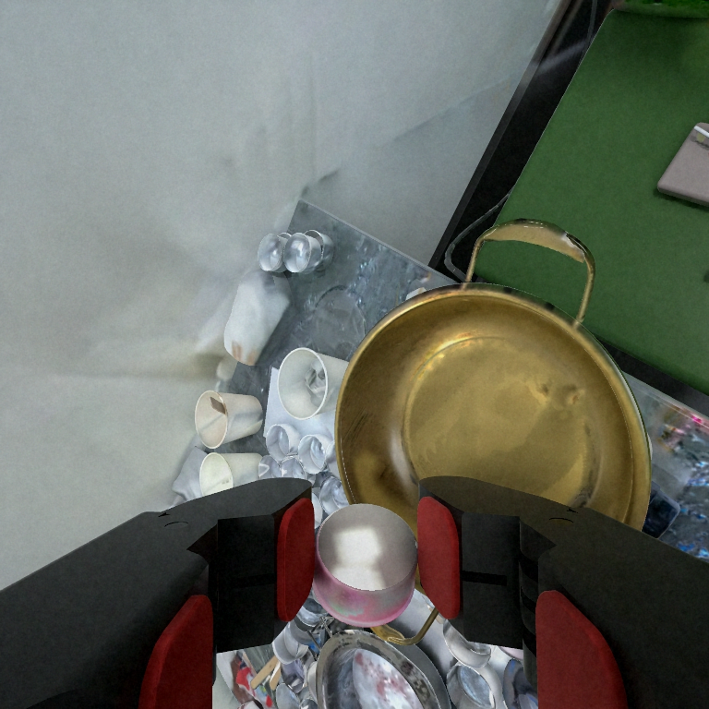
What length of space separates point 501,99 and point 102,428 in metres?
0.751

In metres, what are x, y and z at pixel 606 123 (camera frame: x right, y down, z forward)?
(0.287, -0.263, 0.491)

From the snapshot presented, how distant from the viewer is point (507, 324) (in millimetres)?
283

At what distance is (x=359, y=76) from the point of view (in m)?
0.499

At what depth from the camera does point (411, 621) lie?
15.94 inches

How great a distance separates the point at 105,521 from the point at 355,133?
2.040ft

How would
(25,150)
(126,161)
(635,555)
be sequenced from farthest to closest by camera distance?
1. (126,161)
2. (25,150)
3. (635,555)

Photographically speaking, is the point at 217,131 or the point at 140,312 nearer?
the point at 217,131

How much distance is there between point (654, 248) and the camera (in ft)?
1.514

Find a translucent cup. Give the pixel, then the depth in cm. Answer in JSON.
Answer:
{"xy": [277, 438], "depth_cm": 52.6}

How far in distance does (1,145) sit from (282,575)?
0.389 metres

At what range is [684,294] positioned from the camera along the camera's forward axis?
1.458 feet

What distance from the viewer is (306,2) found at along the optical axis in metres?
0.418

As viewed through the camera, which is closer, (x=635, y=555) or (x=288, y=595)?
(x=635, y=555)

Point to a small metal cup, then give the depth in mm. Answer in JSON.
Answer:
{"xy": [305, 248], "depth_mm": 475}

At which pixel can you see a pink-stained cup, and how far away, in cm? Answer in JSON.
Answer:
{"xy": [375, 590], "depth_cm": 14.9}

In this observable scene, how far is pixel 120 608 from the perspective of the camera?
0.074m

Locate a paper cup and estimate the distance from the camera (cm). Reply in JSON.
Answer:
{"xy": [317, 381], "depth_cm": 44.9}

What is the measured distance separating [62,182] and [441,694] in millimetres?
538

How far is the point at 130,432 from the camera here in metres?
0.552

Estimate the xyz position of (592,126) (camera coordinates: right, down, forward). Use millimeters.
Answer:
(276, -264, 501)
